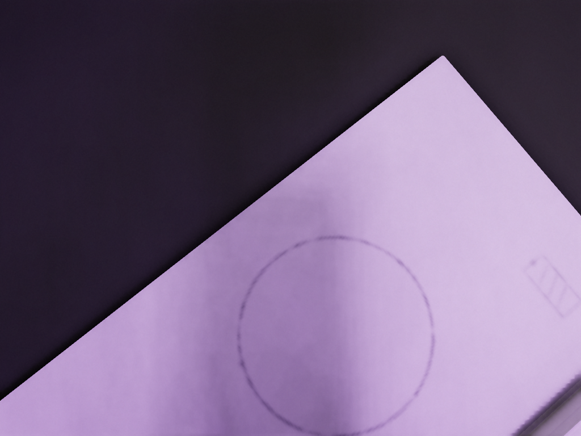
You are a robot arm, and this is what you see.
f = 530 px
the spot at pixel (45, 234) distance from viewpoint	177 mm
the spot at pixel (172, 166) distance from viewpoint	182 mm
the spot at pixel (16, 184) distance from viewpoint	178 mm
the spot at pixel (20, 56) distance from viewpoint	179 mm
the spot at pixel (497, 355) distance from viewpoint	171 mm
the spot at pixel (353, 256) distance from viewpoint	173 mm
